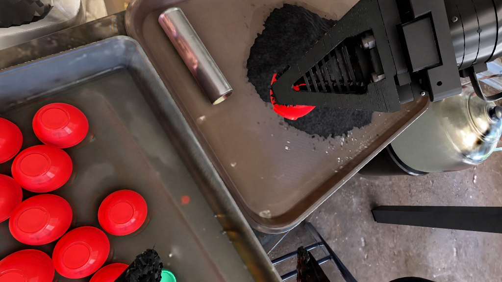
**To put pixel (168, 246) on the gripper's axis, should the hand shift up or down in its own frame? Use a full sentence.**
In the gripper frame, the vertical direction toward pixel (168, 246) is down.

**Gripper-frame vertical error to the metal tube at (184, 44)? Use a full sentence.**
Aligning the fingers with the metal tube, as seen in the wrist camera, takes a vertical move of 1.4 in up.

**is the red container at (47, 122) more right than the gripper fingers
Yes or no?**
no

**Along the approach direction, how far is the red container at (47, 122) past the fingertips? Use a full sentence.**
The gripper's remaining advance to be level with the red container at (47, 122) is 5.1 in.

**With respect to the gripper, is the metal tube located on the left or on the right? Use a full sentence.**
The side of the gripper that the metal tube is on is the left.

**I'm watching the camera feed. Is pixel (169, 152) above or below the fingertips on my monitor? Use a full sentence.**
Pixel (169, 152) appears above the fingertips in the photo.

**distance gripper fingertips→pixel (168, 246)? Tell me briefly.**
Straight-line range from the fingertips to pixel (168, 246): 6.9 in.

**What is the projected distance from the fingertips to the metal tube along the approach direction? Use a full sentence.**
Counting only the direction the gripper points, the metal tube is ahead of the jaw tips by 9.0 in.

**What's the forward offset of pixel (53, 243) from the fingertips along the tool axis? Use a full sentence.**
The approach depth from the fingertips to pixel (53, 243) is about 3.1 in.

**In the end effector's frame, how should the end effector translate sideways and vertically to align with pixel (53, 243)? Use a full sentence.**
To line the gripper up with pixel (53, 243) in its own frame, it should move 6.2 in left and 3.8 in down.

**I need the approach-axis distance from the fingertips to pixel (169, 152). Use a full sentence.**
The fingertips would come level with pixel (169, 152) after a forward move of 6.4 in.

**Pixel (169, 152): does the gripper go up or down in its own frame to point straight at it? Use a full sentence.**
In the end effector's frame, pointing straight at pixel (169, 152) requires the gripper to move down.

